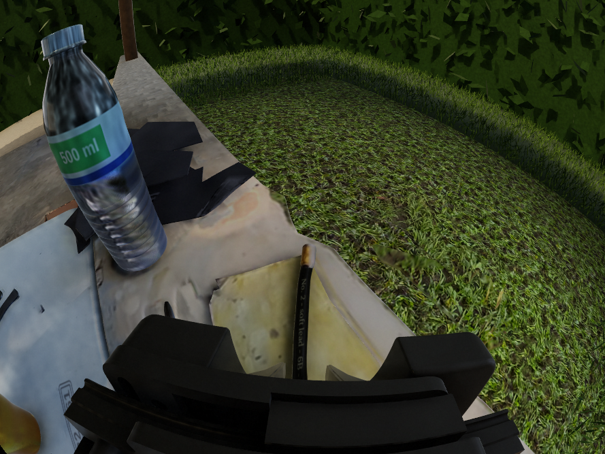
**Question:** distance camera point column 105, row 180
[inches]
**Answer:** Roughly 6 inches.

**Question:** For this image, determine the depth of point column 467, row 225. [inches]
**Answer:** Depth: 54 inches.

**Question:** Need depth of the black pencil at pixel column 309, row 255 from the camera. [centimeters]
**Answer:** About 21 centimeters from the camera.

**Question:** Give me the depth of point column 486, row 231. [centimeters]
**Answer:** I'd say 133 centimeters.

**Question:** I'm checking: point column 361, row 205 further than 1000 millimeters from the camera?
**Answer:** Yes.

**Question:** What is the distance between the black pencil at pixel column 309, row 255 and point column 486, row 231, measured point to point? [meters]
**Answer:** 1.56 meters

